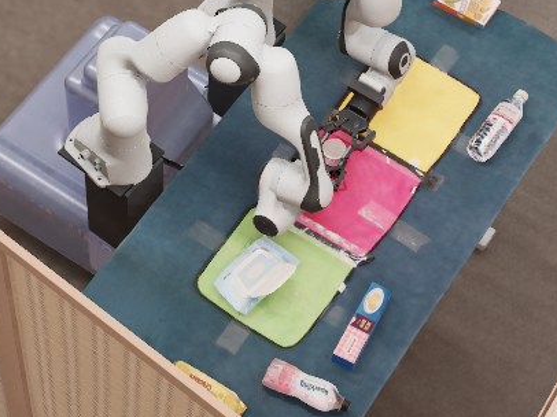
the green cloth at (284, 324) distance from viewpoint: 3.82 metres
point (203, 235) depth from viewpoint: 3.92 metres
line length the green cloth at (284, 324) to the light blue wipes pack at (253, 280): 0.13 metres
